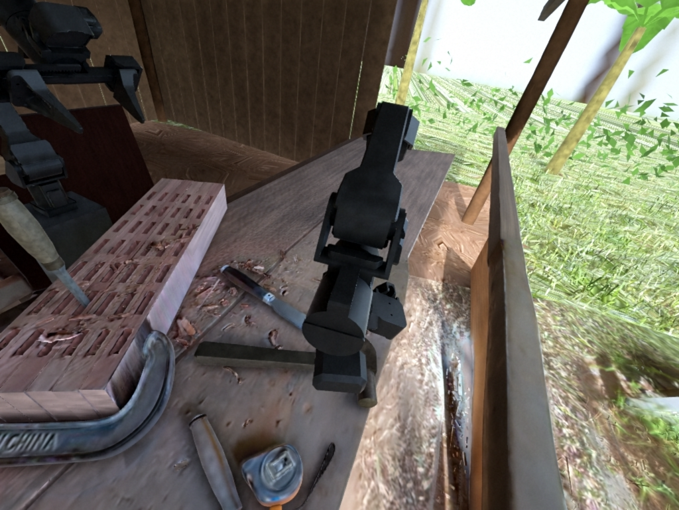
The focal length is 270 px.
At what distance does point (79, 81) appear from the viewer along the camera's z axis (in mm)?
410

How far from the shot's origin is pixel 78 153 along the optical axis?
116.2 cm

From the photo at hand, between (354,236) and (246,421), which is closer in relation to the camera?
(354,236)

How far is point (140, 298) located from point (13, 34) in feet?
1.28

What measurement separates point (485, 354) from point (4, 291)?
190.8 cm

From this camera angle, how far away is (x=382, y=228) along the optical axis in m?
0.25

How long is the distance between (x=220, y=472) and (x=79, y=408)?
0.19m

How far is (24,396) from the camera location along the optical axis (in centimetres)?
30.4

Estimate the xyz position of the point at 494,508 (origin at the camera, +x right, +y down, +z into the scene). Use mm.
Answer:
(158, 258, 279)

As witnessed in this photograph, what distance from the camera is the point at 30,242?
0.32 metres

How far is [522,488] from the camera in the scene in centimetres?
27.3

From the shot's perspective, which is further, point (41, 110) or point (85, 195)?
point (85, 195)

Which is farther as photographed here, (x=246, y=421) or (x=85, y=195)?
(x=85, y=195)

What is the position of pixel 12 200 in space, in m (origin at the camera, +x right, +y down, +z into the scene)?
(-0.353, -0.058, 0.295)

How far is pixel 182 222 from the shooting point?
1.918 feet

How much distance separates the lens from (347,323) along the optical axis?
232mm

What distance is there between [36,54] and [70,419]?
19.13 inches
